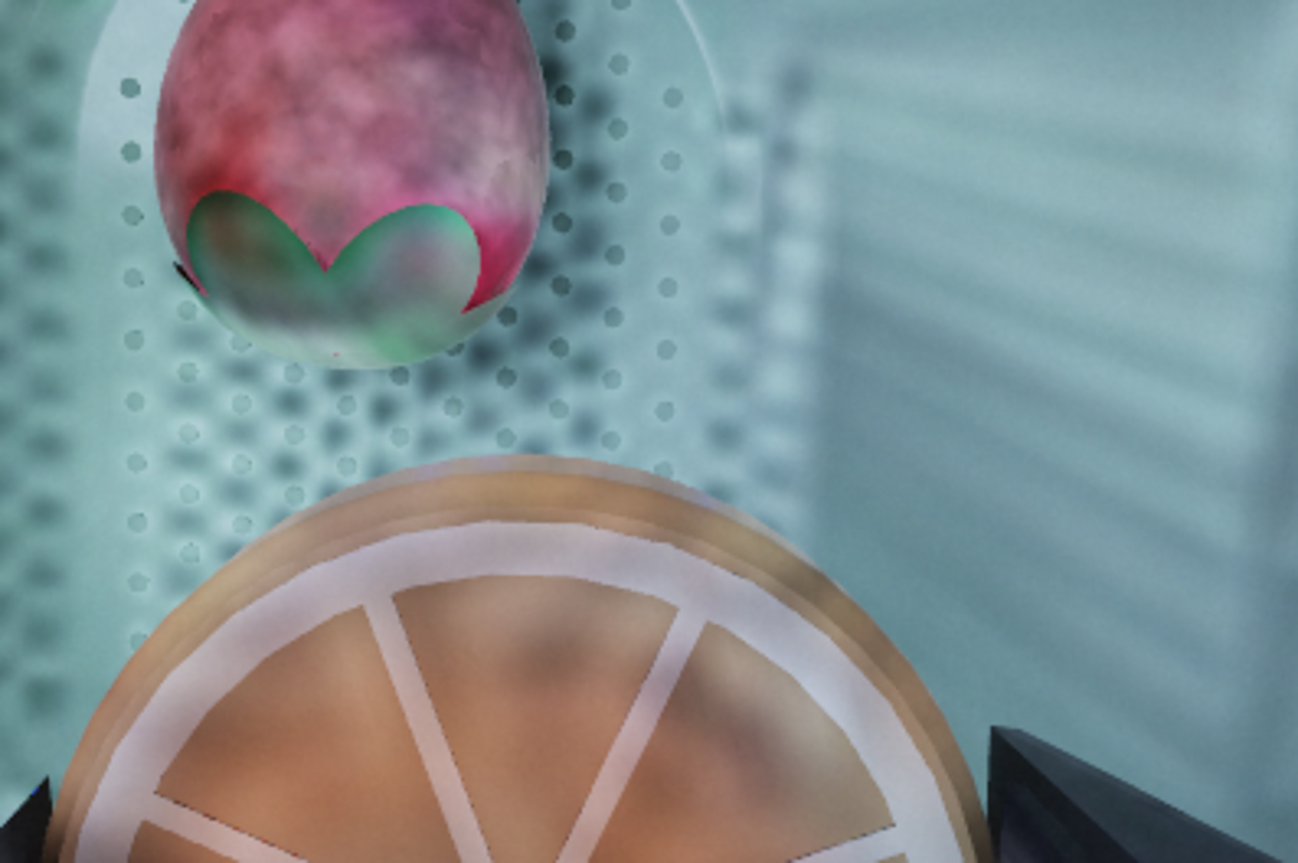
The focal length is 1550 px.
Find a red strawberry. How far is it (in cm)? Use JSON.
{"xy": [361, 217], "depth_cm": 17.2}
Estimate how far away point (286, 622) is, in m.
0.085
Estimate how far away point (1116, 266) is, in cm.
14.9
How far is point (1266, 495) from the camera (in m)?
0.132
